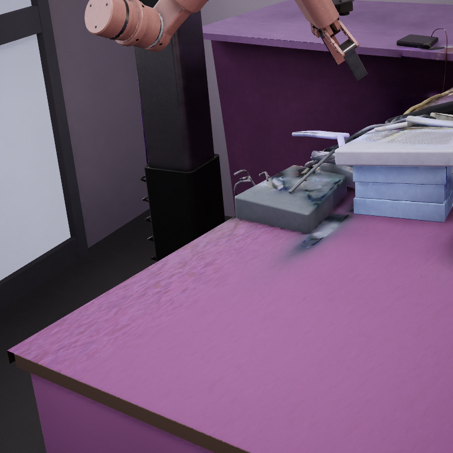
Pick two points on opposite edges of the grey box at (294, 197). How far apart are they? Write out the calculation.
True size ≈ 12.7 cm
Edge pixels: (250, 188), (334, 206)
Apparent size = √((334 − 250)² + (206 − 188)²) = 86 px
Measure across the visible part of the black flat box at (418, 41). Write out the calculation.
True size ≈ 8.7 cm
Edge pixels: (400, 39), (436, 43)
Apparent size = √((436 − 400)² + (43 − 39)²) = 36 px
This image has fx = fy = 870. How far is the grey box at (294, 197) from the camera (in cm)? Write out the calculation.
Distance = focal length × true size ÷ apparent size = 870 × 12.7 ÷ 86 = 128.5 cm
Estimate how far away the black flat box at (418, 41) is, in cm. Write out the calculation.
Distance = focal length × true size ÷ apparent size = 870 × 8.7 ÷ 36 = 210.2 cm
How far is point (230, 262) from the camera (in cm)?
114.6
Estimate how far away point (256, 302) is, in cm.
104.1
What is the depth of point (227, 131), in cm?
269.4
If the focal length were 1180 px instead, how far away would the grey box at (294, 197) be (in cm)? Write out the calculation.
Distance = focal length × true size ÷ apparent size = 1180 × 12.7 ÷ 86 = 174.3 cm
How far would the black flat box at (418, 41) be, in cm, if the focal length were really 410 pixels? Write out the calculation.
Distance = focal length × true size ÷ apparent size = 410 × 8.7 ÷ 36 = 99.1 cm
